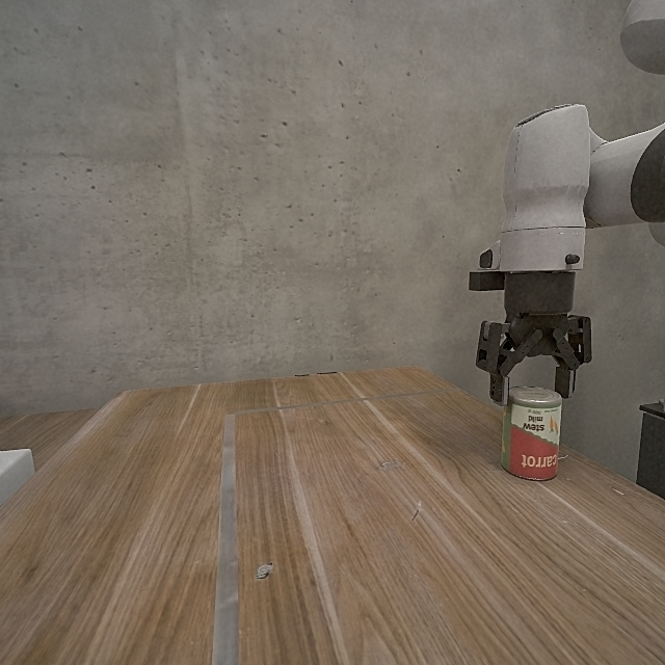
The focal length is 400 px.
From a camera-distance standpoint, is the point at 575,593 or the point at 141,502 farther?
the point at 141,502

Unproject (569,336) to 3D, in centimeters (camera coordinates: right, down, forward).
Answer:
(30.5, 0.5, 51.2)

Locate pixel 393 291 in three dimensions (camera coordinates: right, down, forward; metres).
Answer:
(0.157, -0.106, 1.030)

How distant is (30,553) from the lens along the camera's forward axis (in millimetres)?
386

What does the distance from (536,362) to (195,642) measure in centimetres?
111.5

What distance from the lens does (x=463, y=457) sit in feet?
1.81

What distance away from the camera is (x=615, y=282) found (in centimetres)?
117.0

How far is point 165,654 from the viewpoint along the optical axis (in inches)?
11.02

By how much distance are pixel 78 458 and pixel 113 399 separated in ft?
0.95

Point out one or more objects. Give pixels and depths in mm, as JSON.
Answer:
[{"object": "soup can", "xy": [527, 407], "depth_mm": 477}]

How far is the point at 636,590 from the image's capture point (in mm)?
322

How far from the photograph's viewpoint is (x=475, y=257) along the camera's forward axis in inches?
41.89

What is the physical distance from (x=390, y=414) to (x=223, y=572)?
1.396 feet

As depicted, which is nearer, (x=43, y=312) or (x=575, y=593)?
(x=575, y=593)

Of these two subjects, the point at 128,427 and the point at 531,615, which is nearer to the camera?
the point at 531,615

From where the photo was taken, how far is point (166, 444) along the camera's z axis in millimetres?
623

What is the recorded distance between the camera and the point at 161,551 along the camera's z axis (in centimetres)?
38.3

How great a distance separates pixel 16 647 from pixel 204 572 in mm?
133
